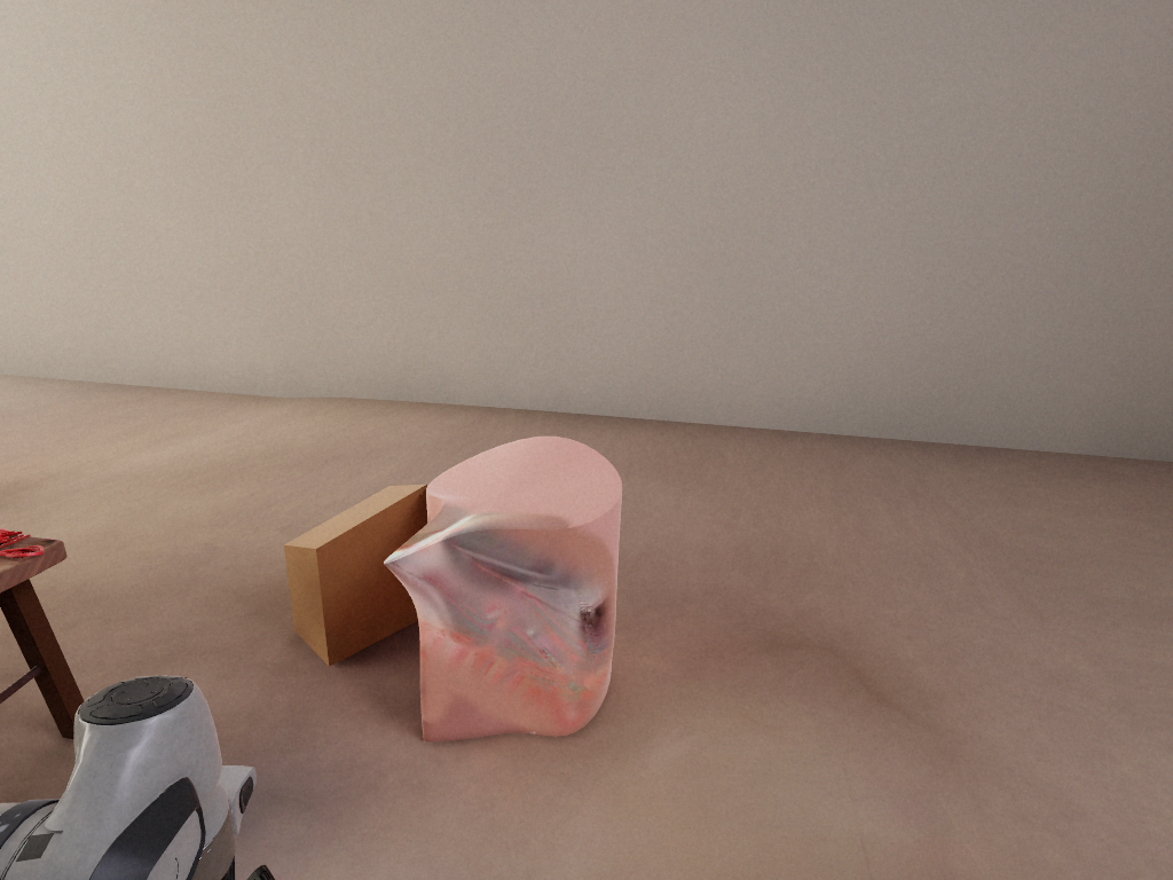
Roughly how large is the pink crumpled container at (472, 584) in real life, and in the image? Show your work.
True size ≈ 48.6 cm
Edges: (499, 445), (512, 733)
Apparent size = sqrt((512 - 499)^2 + (733 - 445)^2) = 288 px
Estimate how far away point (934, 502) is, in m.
1.834
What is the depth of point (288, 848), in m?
0.760
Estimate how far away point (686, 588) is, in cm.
134.5
